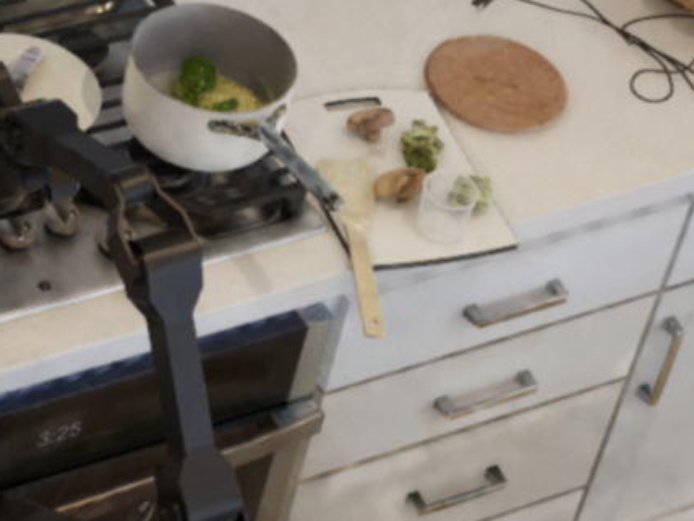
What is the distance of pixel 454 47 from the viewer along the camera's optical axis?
14.623 feet

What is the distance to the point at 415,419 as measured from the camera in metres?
4.462

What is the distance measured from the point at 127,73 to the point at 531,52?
24.78 inches

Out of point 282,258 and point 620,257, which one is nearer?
point 282,258

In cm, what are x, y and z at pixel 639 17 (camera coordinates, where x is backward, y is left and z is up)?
(-460.1, -38.6, 32.1)

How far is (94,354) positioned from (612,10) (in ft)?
3.299

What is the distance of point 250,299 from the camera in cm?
405.0

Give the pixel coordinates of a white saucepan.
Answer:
(248, 133)

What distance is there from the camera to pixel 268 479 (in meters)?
4.347

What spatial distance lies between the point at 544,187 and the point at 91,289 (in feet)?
2.082

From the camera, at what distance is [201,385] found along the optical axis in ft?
11.809

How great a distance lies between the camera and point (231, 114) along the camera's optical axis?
4035 mm

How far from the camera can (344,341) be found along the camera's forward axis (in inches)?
167.27

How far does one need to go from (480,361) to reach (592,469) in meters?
0.438

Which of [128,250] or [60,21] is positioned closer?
[128,250]

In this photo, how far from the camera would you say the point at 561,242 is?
4365 mm

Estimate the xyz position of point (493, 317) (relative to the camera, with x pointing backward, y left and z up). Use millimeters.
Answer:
(-4341, -183, -71)
